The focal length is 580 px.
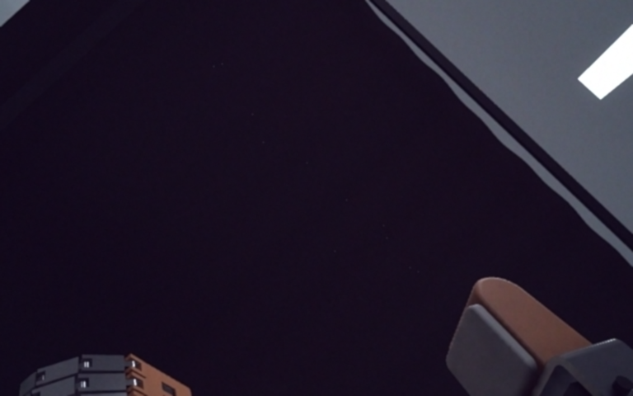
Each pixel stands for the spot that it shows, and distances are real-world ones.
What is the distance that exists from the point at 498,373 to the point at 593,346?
0.023m

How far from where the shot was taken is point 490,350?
0.475 ft

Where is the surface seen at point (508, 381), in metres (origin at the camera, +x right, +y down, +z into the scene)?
(0.046, 0.044, 0.140)

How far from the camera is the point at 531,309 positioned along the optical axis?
15.1cm

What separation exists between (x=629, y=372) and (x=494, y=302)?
3.4 cm

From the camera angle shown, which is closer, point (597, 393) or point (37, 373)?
point (597, 393)

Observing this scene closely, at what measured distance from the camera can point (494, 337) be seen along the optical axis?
0.143 m

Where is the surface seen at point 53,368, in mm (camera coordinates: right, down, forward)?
(-407, 263, 898)

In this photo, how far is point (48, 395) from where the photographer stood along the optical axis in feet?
2.807

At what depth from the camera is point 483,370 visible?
0.484ft

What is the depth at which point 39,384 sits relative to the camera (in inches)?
34.50

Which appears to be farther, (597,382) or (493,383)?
(493,383)

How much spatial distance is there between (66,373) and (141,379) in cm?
11.1

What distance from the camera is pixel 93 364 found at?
0.902 m

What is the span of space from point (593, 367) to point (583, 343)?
0.053 feet

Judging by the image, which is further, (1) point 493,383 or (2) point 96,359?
(2) point 96,359

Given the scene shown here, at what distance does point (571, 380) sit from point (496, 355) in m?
0.018

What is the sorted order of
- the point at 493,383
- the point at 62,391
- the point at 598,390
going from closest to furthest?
the point at 598,390
the point at 493,383
the point at 62,391

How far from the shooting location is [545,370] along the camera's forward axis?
0.438 feet

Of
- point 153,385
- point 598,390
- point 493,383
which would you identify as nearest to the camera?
point 598,390

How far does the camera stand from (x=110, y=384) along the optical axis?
0.882 meters

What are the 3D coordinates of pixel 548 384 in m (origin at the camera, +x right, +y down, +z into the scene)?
(0.054, 0.043, 0.135)
